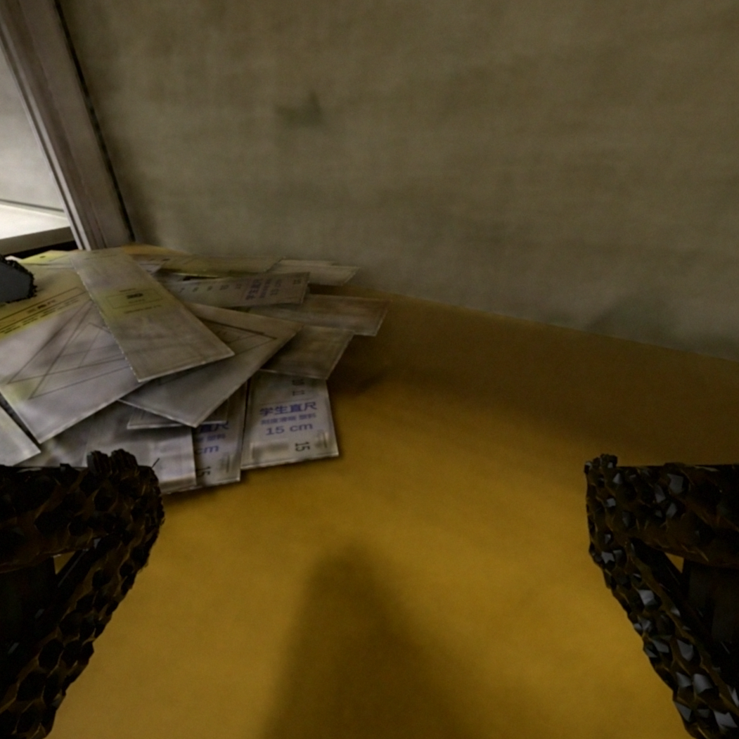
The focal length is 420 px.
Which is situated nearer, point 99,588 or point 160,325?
point 99,588

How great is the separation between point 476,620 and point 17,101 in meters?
0.63

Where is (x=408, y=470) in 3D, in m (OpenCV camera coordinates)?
(0.015, 0.039, 0.158)

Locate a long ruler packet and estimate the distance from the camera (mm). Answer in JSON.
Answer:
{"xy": [128, 302], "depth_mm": 230}

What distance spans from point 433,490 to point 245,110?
13.21 inches

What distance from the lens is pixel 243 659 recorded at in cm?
10.3

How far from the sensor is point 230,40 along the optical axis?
31.8 centimetres

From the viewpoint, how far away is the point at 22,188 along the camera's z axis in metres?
0.54

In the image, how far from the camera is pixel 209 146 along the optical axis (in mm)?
376

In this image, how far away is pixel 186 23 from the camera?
1.089 ft

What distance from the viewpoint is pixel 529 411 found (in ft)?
0.61

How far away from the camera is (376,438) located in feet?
0.57

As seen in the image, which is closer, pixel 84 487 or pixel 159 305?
pixel 84 487

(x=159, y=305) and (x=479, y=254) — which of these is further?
(x=479, y=254)

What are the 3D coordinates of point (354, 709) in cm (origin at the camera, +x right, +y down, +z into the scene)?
(-0.3, 7.8, 9.3)

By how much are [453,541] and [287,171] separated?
316mm

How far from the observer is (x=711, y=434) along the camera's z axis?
0.17 m

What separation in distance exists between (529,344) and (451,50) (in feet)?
0.57
